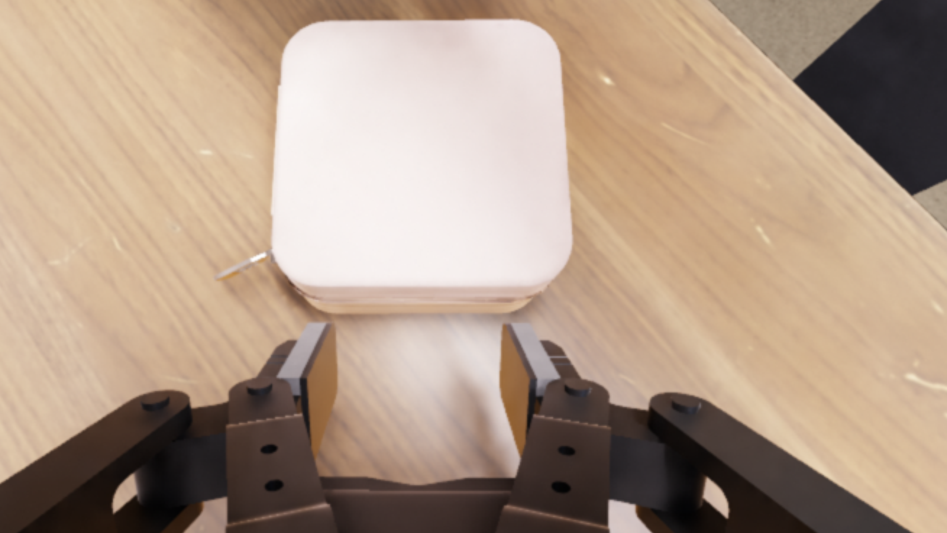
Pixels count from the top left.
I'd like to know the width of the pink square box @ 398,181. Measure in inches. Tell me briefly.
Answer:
About 3.8 inches, judging by the image.
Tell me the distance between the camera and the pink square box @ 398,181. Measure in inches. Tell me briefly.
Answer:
About 7.3 inches.
